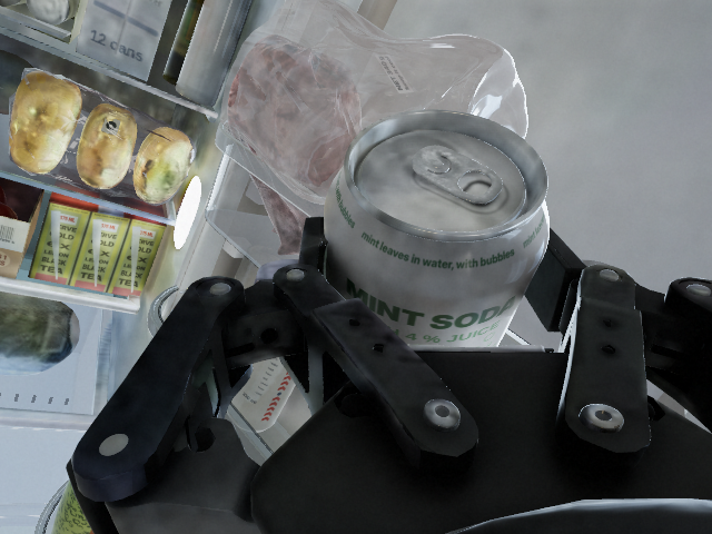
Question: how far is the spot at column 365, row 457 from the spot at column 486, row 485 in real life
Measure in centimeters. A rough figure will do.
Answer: Just about 2 cm.

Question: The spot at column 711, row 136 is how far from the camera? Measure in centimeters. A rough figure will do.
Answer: Its depth is about 31 cm.

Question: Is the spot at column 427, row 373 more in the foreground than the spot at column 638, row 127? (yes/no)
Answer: Yes.

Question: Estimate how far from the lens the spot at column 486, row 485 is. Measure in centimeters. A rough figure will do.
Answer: The spot at column 486, row 485 sits about 7 cm away.

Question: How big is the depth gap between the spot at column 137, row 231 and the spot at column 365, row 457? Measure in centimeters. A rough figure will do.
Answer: 65 cm more distance.

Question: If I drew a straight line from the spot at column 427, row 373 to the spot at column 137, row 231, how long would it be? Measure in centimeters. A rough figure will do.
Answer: roughly 74 cm

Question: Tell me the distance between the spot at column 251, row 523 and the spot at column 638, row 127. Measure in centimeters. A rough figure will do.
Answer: It's about 36 cm.

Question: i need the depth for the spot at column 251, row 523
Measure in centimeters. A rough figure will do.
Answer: The spot at column 251, row 523 sits about 7 cm away.

